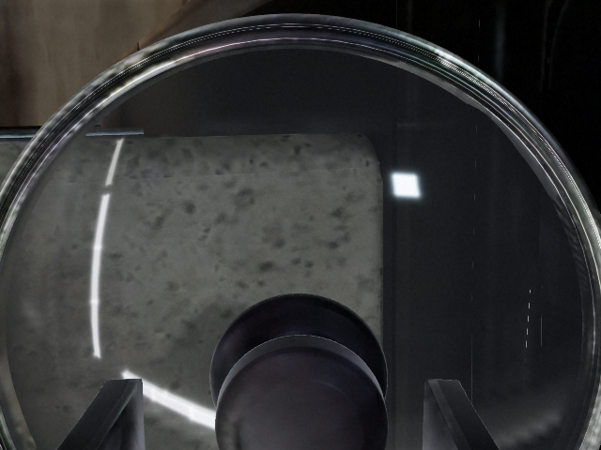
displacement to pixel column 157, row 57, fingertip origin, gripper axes Left: 1.4 inches / up: 3.2 inches / forward: 1.8 inches.
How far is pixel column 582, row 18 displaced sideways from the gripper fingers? Right: 3.8 inches.
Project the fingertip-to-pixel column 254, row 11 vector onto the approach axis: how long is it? ~9.4 inches.
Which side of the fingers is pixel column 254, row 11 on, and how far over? Left: 0.9 inches.
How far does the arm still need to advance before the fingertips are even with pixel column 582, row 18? ~3.1 inches.
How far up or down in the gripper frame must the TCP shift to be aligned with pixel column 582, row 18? Up: 3.9 inches.
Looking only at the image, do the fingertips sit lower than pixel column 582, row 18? Yes.
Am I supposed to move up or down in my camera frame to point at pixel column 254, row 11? Up.
